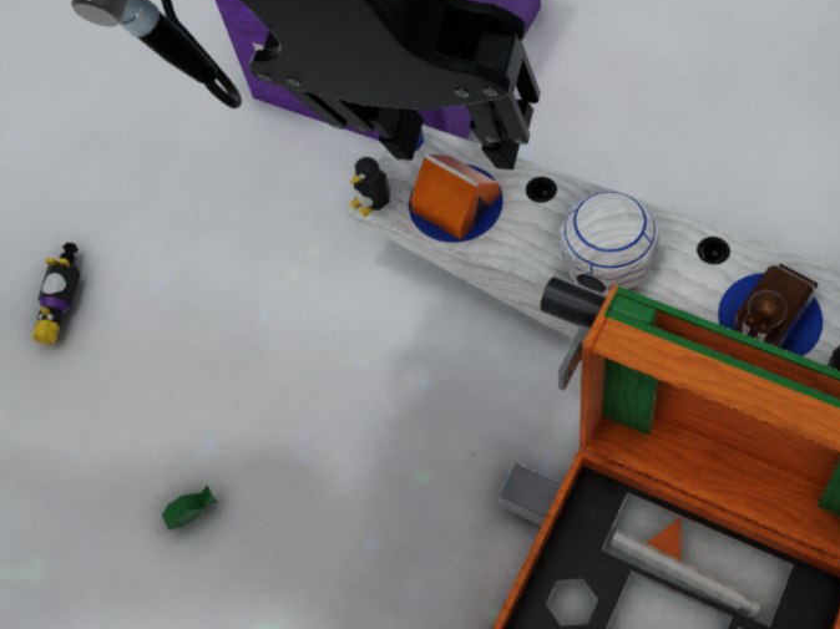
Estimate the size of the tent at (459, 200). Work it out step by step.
Real size ≈ 3.3 cm
Edges: (417, 177), (483, 213)
Apparent size = √((483 − 417)² + (213 − 177)²) = 75 px
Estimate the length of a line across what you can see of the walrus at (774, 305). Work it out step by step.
Real size ≈ 2.2 cm
Edges: (751, 290), (797, 320)
Apparent size = √((797 − 751)² + (320 − 290)²) = 55 px
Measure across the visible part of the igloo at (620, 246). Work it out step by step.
Real size ≈ 4.2 cm
Edges: (562, 224), (655, 259)
Apparent size = √((655 − 562)² + (259 − 224)²) = 99 px
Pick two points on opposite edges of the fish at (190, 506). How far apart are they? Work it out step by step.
Real size ≈ 2.4 cm
Edges: (163, 520), (214, 495)
Apparent size = √((214 − 163)² + (520 − 495)²) = 57 px
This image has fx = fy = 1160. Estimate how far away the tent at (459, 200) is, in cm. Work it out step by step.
Distance from the camera = focal length × real size / apparent size = 1160 × 3.3 / 75 = 51.0 cm
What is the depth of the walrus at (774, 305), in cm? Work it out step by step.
Distance from the camera = focal length × real size / apparent size = 1160 × 2.2 / 55 = 46.4 cm
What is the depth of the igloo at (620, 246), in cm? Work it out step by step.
Distance from the camera = focal length × real size / apparent size = 1160 × 4.2 / 99 = 49.2 cm
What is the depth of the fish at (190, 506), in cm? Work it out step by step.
Distance from the camera = focal length × real size / apparent size = 1160 × 2.4 / 57 = 48.8 cm
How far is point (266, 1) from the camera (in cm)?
32.5
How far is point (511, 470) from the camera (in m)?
0.474
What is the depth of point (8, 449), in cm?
51.8
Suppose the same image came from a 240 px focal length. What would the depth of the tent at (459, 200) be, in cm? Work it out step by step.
Distance from the camera = focal length × real size / apparent size = 240 × 3.3 / 75 = 10.6 cm
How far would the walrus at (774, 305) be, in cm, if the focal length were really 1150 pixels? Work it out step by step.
Distance from the camera = focal length × real size / apparent size = 1150 × 2.2 / 55 = 46.0 cm
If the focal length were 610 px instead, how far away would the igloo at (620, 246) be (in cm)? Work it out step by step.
Distance from the camera = focal length × real size / apparent size = 610 × 4.2 / 99 = 25.9 cm
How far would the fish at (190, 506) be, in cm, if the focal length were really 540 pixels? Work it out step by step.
Distance from the camera = focal length × real size / apparent size = 540 × 2.4 / 57 = 22.7 cm
